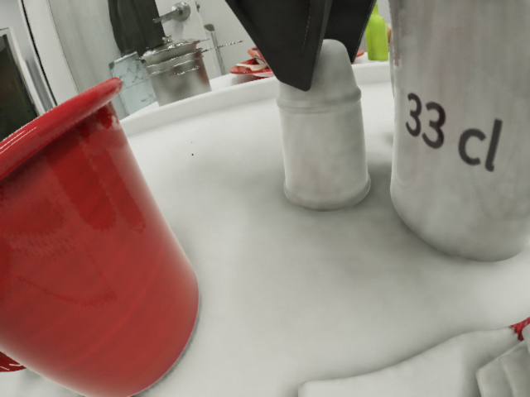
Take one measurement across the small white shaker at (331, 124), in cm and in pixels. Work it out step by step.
Real size ≈ 3.6 cm
Edges: (280, 129), (363, 122)
Size in the image = √((363 - 280)² + (129 - 122)²) = 83 px
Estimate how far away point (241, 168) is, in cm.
16.4
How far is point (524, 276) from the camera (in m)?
0.06
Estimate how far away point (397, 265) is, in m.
0.09
